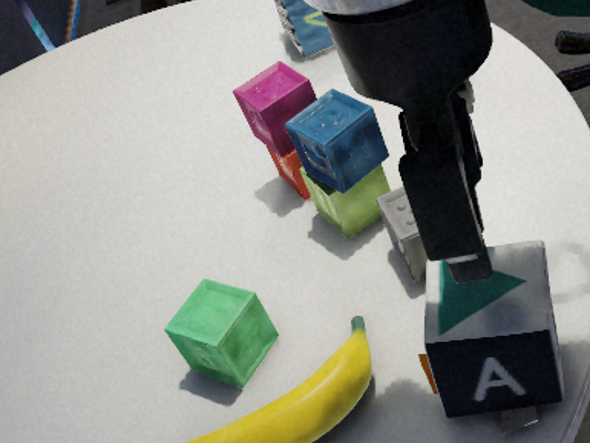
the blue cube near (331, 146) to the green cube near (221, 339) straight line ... 17.2 centimeters
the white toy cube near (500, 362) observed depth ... 50.0 centimeters
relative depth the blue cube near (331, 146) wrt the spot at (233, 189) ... -17.2 centimeters
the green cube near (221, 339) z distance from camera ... 60.1 centimeters
